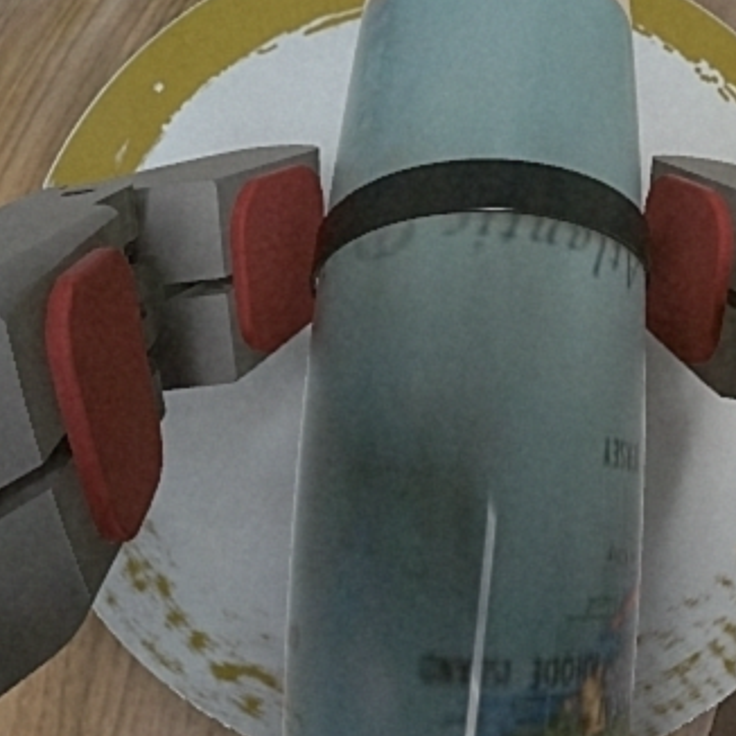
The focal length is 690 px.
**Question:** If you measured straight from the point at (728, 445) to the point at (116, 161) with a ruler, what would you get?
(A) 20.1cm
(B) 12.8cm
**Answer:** (A) 20.1cm

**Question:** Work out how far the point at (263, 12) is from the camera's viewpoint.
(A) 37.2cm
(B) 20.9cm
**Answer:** (B) 20.9cm

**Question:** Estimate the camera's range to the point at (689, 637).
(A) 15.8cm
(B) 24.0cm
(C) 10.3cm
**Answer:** (A) 15.8cm

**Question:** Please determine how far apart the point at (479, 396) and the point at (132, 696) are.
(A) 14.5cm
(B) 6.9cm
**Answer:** (A) 14.5cm

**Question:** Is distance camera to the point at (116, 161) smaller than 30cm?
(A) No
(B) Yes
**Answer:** (B) Yes

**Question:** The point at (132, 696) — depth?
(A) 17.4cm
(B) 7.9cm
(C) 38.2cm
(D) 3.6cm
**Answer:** (A) 17.4cm

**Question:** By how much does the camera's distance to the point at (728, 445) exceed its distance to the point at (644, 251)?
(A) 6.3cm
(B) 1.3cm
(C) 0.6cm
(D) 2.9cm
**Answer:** (A) 6.3cm

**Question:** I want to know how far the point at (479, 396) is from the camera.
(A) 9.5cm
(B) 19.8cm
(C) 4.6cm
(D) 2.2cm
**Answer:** (A) 9.5cm

